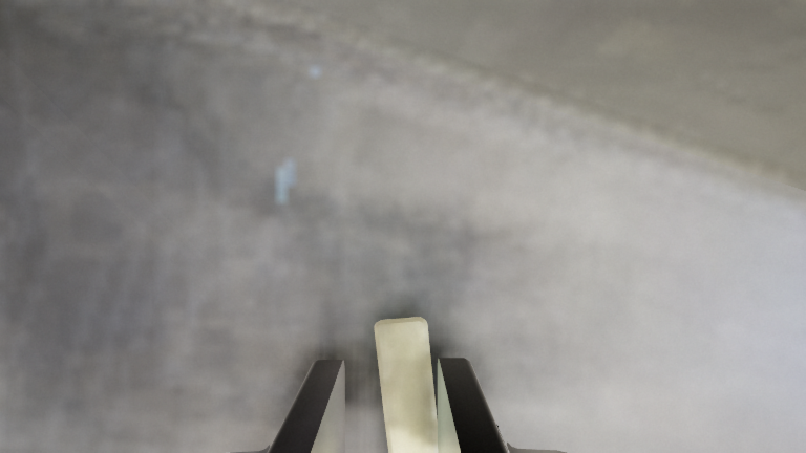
**how much do we shift the wrist sideways to center the fingers on pixel 628,227
Answer in a sentence.**
To line the gripper up with pixel 628,227, it needs to move 5.2 cm right.

**Estimate how far from the lens pixel 628,227 is. Answer in a sentence.**
Relative to the camera, pixel 628,227 sits at a depth of 9.8 cm.

**What is the vertical displacement of pixel 532,206 from the gripper axis in the end effector's frame? Answer in a sentence.**
The end-effector-frame vertical offset from the gripper line to pixel 532,206 comes out to 4.1 cm up.

**Left or right: which way must the jaws travel to line up with pixel 768,396? Answer in a sentence.**
The lateral correction needed for pixel 768,396 is to the right.

**Up or down, going by the wrist camera, to point the end effector at pixel 628,227? Answer in a sentence.**
Judging by the wrist camera, the tool tip reaches alignment with pixel 628,227 by moving up.

**Quick one: lateral offset from the jaws to pixel 532,206? Answer in a sentence.**
The side offset from the fingertips to pixel 532,206 works out to 3.0 cm right.

**What is the remaining forward travel for the fingers to reach pixel 768,396? Answer in a sentence.**
Counting only the direction the gripper points, pixel 768,396 is ahead of the jaw tips by 2.3 cm.

**How far is pixel 532,206 beyond where the jaws currently end, along the gripper axis? Answer in a sentence.**
Along where the gripper points, the separation between its tips and pixel 532,206 is 0.8 cm.

